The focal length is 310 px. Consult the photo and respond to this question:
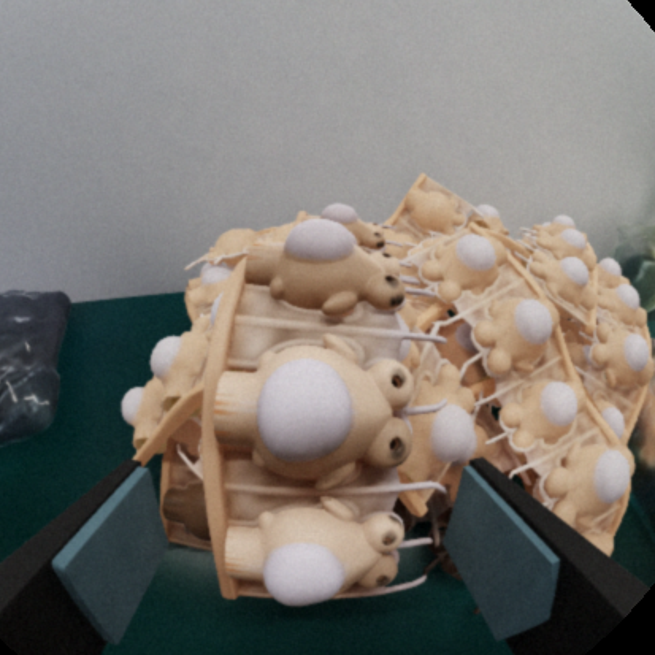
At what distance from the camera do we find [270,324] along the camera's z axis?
3.00 inches

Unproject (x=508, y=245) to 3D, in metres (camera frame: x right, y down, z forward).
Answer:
(0.118, -0.051, 0.172)

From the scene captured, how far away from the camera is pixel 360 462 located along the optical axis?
69mm

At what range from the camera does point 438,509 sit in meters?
0.117

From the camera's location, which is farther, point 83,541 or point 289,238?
point 289,238

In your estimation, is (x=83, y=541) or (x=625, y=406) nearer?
(x=83, y=541)

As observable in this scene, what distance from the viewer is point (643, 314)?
0.397ft

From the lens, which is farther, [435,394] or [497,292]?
[497,292]

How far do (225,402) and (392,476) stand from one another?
0.043 metres

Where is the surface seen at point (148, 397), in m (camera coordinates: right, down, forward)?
(-0.083, 0.034, 0.125)

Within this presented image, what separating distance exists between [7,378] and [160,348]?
0.162 m

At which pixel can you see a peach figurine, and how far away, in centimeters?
[306,273], 7.5 centimeters

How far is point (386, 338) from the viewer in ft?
0.252

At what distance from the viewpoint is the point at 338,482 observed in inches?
2.47

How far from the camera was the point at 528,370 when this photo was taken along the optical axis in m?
0.114

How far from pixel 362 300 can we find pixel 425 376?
0.043 metres

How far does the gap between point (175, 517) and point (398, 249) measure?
20.0 cm

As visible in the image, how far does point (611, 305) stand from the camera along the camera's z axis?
0.130 m
